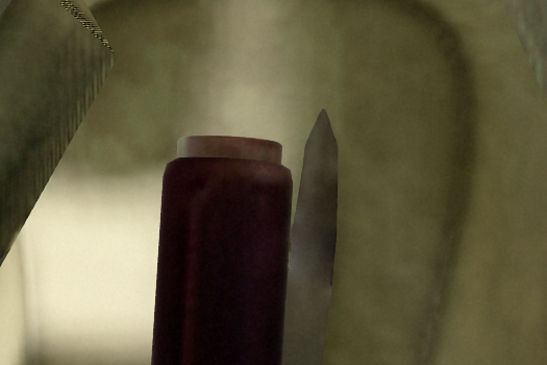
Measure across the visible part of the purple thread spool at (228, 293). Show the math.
True span ≈ 1.9 cm
Edges: (155, 290), (286, 297)
Apparent span = √((286 − 155)² + (297 − 290)²) = 131 px
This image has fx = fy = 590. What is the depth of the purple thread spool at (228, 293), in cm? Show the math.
Distance = focal length × true span ÷ apparent span = 590 × 1.9 ÷ 131 = 8.6 cm
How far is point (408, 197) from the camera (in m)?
0.15
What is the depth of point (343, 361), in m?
0.16
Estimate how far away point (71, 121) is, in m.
0.07
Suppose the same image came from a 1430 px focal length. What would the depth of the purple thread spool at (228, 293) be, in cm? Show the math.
Distance = focal length × true span ÷ apparent span = 1430 × 1.9 ÷ 131 = 20.7 cm
